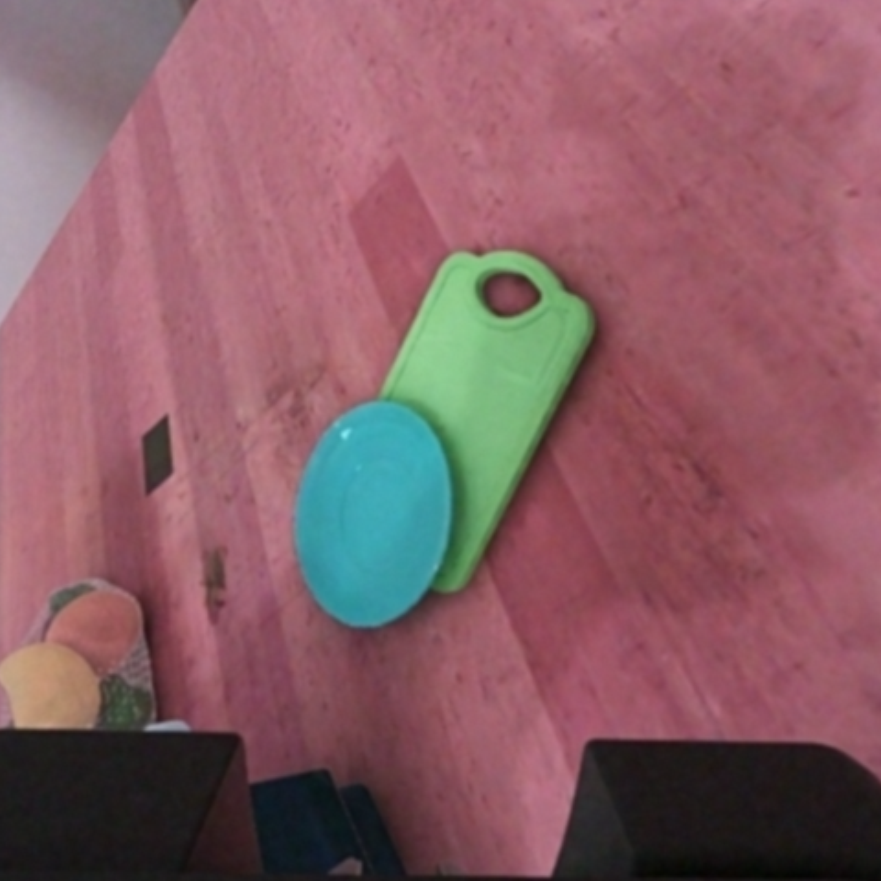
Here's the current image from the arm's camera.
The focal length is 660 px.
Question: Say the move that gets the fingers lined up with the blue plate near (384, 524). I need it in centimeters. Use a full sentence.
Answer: Before approaching the blue plate near (384, 524), the arm must first move 1.0 centimeters to the left and 0.3 centimeters up.

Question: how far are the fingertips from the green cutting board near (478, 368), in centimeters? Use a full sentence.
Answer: The separation between the fingertips and the green cutting board near (478, 368) measures 18.6 centimeters.

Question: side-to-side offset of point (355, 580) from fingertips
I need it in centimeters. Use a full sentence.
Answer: The left/right displacement of point (355, 580) relative to the tool tip is 2.3 centimeters to the left.

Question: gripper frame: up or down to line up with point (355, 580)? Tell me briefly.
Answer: You'd move down.

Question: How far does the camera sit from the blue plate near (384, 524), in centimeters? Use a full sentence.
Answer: Looking through the camera, the blue plate near (384, 524) is about 29.5 centimeters away.

